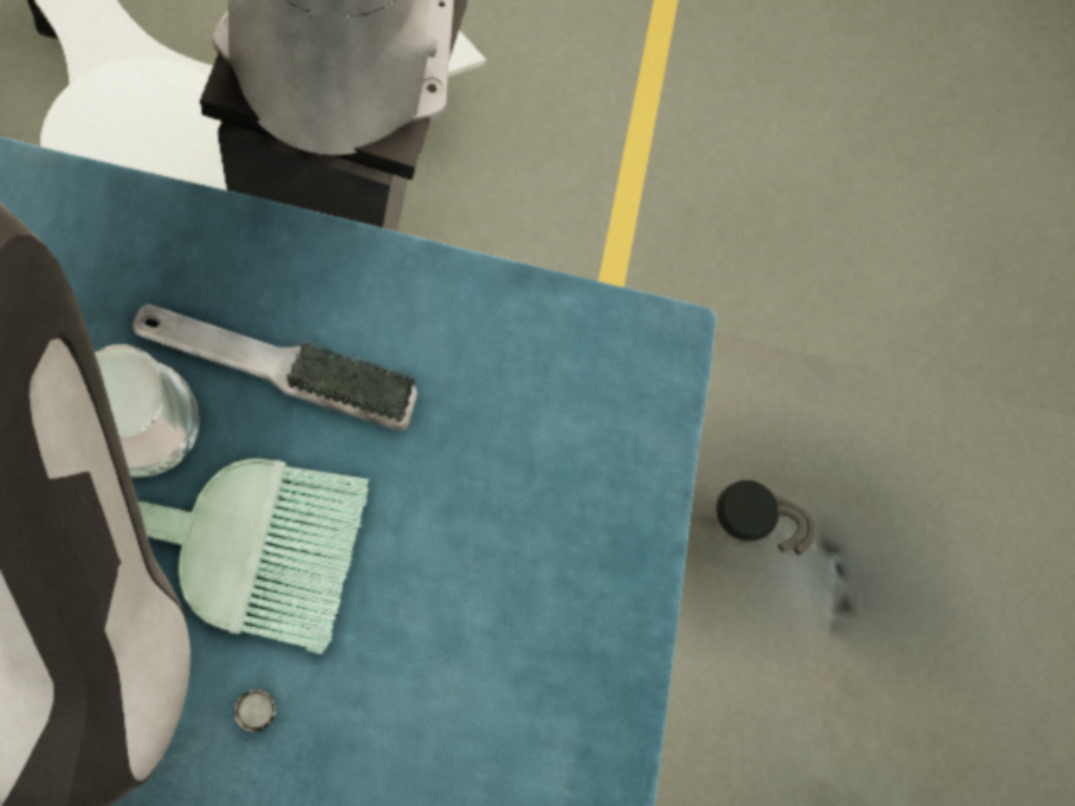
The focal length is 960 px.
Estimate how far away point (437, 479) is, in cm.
68.8
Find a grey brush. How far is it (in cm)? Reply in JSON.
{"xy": [397, 397], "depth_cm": 66.7}
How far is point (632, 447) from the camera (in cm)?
71.4
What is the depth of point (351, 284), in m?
0.720
